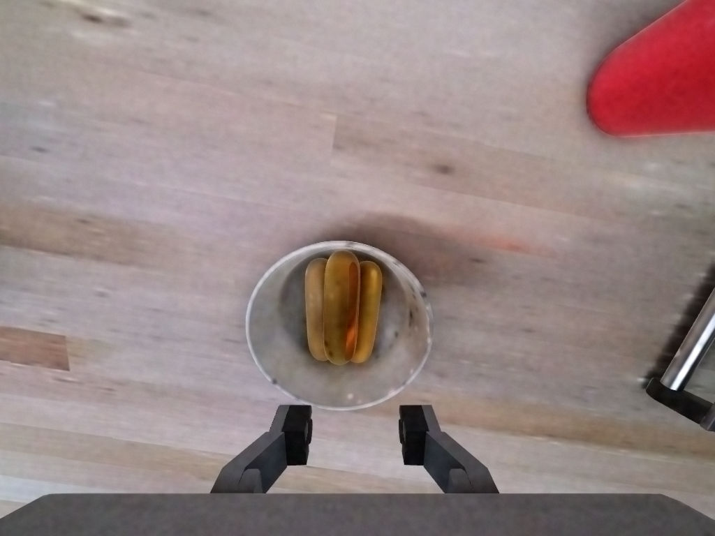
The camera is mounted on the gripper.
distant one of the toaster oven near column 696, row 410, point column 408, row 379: the toaster oven near column 696, row 410
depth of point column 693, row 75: 11.4 cm
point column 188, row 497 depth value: 8.1 cm
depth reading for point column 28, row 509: 7.8 cm
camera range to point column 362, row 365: 20.8 cm
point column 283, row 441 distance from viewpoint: 11.3 cm
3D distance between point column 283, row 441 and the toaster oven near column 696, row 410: 29.2 cm
